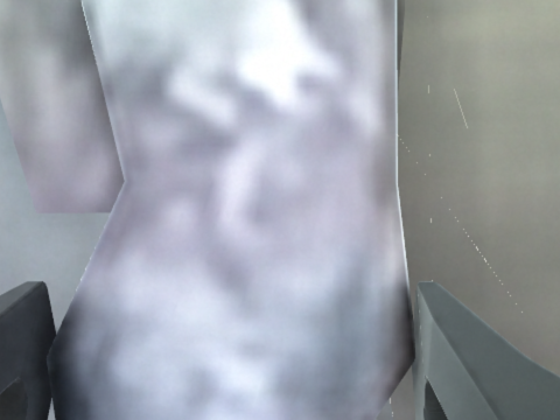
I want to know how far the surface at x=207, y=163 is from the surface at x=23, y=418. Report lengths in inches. 1.6 inches.
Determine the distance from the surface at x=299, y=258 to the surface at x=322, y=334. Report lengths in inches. 0.4 inches.
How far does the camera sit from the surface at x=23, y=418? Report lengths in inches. 4.6 inches.
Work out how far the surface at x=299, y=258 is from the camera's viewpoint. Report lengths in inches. 4.6 inches.
